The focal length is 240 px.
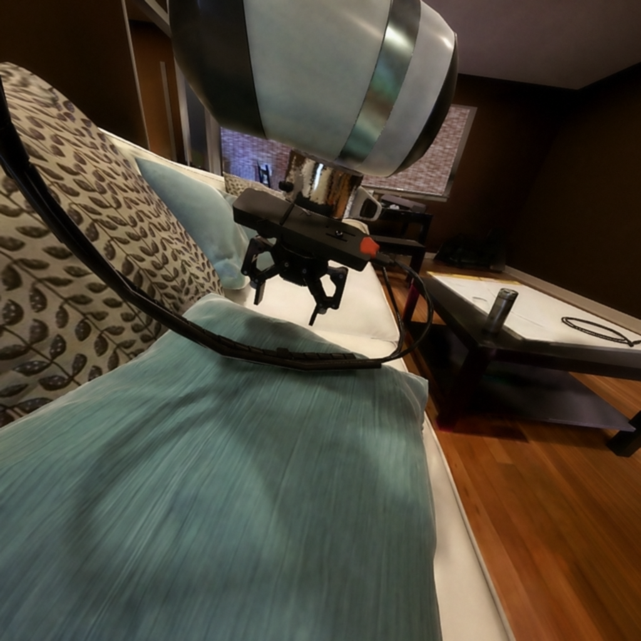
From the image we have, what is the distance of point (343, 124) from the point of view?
6.10 inches

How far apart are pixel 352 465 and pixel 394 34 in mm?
252

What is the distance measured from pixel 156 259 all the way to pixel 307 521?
352 millimetres

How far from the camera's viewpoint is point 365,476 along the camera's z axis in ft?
0.518

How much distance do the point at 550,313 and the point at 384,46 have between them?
143.1 centimetres

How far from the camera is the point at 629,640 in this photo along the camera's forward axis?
1.774 ft

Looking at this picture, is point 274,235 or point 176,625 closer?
point 176,625

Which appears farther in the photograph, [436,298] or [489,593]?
[436,298]

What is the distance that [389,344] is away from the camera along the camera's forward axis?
2.070ft

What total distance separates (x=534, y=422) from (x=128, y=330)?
151.3 centimetres

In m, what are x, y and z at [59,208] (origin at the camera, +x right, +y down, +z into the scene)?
(-0.118, -0.051, 0.109)

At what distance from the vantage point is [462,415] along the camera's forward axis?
3.551 feet

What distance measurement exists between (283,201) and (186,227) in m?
0.436

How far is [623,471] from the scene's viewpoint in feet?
3.034

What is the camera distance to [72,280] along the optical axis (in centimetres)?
23.5

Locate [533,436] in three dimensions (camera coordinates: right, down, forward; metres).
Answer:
(0.895, 0.489, 1.023)

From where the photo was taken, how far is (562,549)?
67.8 cm

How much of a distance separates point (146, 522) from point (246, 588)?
0.205ft

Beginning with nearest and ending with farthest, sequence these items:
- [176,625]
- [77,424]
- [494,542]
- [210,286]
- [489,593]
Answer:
1. [176,625]
2. [77,424]
3. [489,593]
4. [210,286]
5. [494,542]

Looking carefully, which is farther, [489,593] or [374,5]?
[489,593]

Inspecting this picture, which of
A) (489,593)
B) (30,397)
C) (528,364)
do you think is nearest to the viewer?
(30,397)

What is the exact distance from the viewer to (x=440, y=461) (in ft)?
1.148

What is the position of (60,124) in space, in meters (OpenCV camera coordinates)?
(-0.320, -0.240, 0.299)
